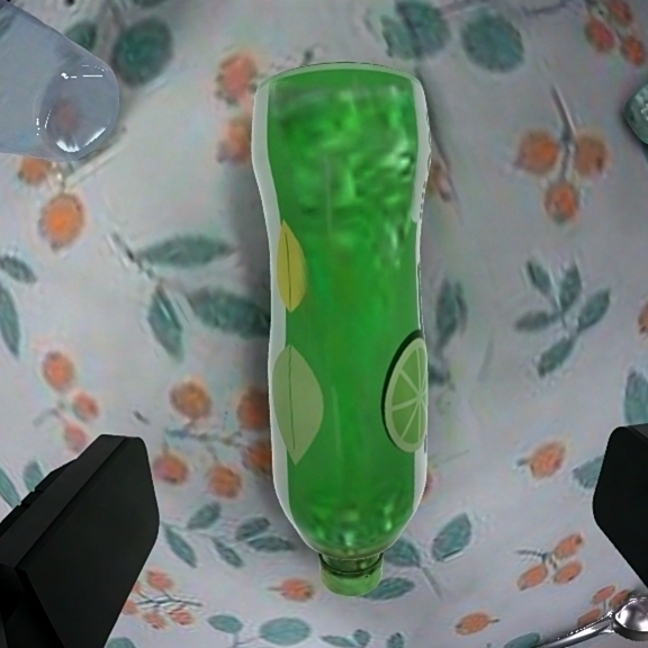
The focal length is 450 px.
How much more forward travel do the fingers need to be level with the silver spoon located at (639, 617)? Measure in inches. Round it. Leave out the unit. 4
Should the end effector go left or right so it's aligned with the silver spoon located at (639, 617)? right
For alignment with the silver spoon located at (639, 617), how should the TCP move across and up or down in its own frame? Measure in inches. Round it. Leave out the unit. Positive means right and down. (9, 9)
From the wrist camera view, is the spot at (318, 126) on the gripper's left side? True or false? True
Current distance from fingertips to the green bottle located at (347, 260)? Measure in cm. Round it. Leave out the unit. 7
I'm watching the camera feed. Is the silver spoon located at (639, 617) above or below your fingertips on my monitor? Below
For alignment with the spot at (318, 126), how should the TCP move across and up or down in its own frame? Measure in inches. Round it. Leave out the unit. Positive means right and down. (-1, -3)
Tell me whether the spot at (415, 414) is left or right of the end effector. right
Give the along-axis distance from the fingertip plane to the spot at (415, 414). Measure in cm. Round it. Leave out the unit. 7
